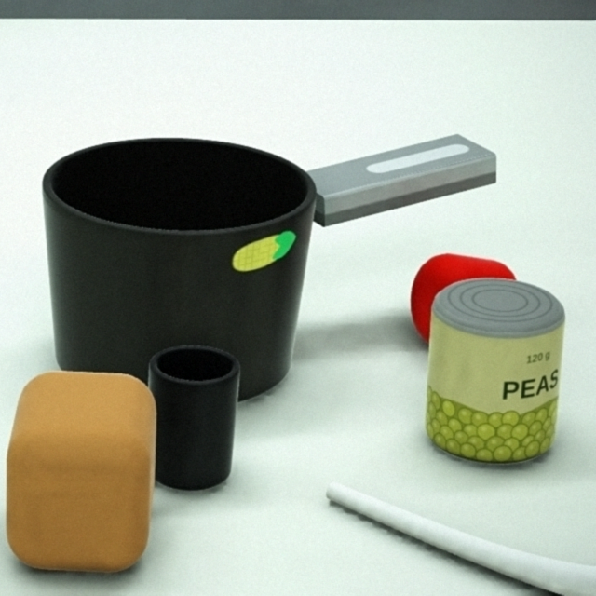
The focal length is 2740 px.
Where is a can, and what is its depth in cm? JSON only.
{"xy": [488, 320], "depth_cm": 89.6}
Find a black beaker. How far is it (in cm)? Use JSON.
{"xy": [206, 414], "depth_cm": 87.9}
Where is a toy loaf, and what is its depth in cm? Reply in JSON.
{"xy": [64, 432], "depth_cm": 82.3}
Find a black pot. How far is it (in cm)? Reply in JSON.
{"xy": [217, 266], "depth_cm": 92.0}
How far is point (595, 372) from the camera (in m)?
0.983
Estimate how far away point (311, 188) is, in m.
0.953
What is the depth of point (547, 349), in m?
0.900
